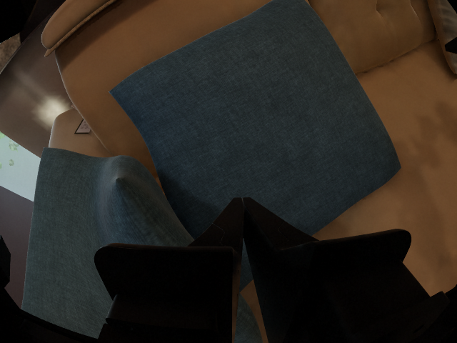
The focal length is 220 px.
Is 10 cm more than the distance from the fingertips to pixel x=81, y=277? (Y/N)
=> N.
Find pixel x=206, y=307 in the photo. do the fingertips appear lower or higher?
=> Higher.
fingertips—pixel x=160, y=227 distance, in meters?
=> 0.080 m.
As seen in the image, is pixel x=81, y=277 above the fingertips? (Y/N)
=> N.
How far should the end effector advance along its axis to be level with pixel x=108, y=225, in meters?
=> 0.060 m.
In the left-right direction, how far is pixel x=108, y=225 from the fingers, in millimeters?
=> 119 mm to the left.
